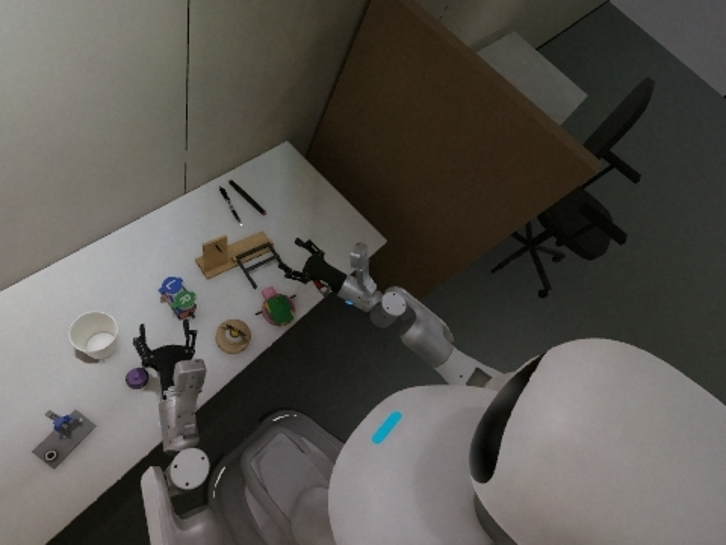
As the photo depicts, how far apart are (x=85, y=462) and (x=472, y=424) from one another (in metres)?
0.767

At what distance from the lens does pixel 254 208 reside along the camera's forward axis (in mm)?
1180

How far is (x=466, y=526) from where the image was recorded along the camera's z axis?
0.469m

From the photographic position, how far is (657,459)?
0.858 ft

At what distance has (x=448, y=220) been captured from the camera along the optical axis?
1.363 meters

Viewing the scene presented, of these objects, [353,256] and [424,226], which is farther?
[424,226]

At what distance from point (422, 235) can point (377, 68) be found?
58.5 cm

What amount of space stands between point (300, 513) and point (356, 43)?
1.461m

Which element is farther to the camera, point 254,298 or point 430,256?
point 430,256

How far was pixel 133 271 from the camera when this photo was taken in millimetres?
954

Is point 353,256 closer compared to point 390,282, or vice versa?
point 353,256

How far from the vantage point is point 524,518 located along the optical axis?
0.996 ft

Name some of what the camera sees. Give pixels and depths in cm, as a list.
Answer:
- white container (99, 339): 85.1 cm
- lidded container (173, 289): 90.0 cm
- eye (232, 344): 94.4 cm
- grey blue stand (47, 451): 71.6 cm

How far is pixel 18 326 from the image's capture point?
802 millimetres

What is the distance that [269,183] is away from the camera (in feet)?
4.098

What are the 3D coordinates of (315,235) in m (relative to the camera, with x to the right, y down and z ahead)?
(-0.155, -0.119, 1.232)

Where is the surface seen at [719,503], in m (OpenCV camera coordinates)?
(0.212, 0.138, 0.255)

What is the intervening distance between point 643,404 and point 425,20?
1.056m
